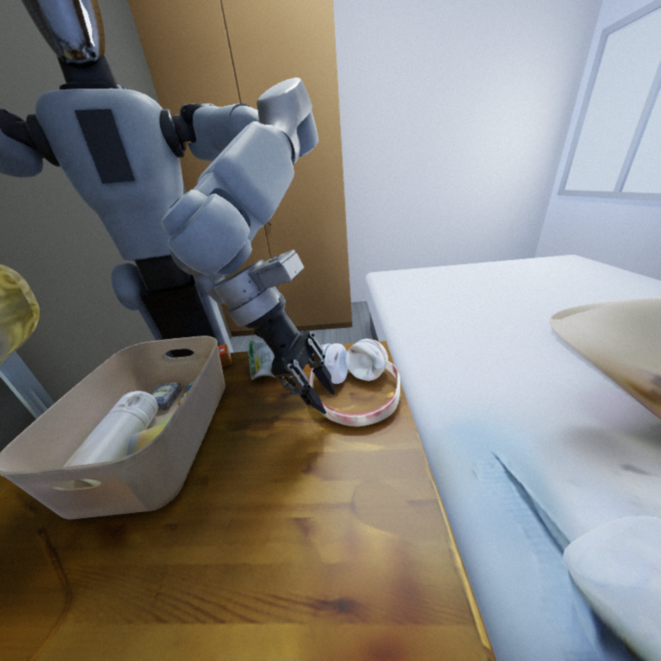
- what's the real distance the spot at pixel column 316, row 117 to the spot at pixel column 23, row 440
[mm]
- My estimate is 1957 millimeters.
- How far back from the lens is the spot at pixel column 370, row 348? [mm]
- About 556 millimeters from the camera.
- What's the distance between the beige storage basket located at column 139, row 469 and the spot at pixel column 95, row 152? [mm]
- Straight line: 711 millimeters.
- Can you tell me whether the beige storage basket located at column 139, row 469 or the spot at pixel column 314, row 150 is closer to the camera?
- The beige storage basket located at column 139, row 469 is in front.
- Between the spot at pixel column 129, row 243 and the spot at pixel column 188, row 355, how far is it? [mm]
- Around 403 millimeters, point to point.
